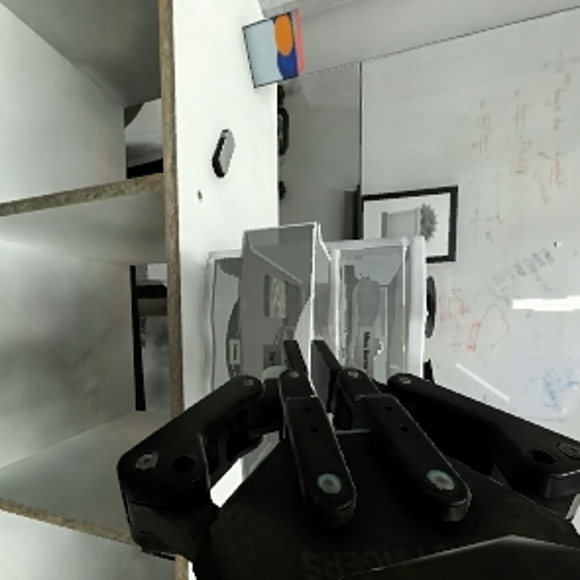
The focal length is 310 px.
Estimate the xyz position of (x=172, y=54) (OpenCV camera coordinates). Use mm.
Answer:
(-93, -168, 257)

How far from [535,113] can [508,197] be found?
0.272m

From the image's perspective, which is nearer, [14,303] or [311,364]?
[311,364]

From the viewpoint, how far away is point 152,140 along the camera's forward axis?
0.940 m

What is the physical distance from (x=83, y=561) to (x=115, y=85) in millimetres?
803

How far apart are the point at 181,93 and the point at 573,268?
4.476 feet

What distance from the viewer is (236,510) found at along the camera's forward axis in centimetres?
6.2

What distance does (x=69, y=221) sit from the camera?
0.311m

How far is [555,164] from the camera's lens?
1221 mm

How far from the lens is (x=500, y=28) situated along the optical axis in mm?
1295

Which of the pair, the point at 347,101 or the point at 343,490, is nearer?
the point at 343,490

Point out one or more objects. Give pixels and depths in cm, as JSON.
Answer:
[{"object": "multicoloured cube", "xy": [270, 44], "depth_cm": 41.2}]

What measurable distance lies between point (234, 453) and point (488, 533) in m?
0.076

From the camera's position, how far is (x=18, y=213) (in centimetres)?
28.2

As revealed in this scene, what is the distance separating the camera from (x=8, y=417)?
343mm

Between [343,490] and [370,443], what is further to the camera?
[370,443]

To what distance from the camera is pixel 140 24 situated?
1.538 feet

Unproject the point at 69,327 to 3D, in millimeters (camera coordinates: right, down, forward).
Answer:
(-349, 68, 448)
